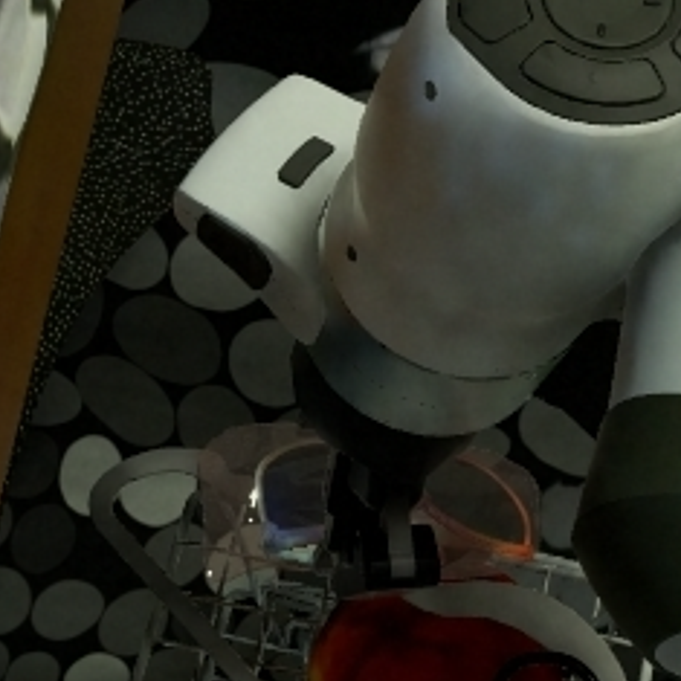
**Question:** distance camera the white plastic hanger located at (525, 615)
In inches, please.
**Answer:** 32.1

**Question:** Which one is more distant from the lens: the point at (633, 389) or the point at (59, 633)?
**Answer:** point at (59, 633)

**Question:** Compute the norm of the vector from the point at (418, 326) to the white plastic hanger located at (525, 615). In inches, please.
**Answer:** 13.8

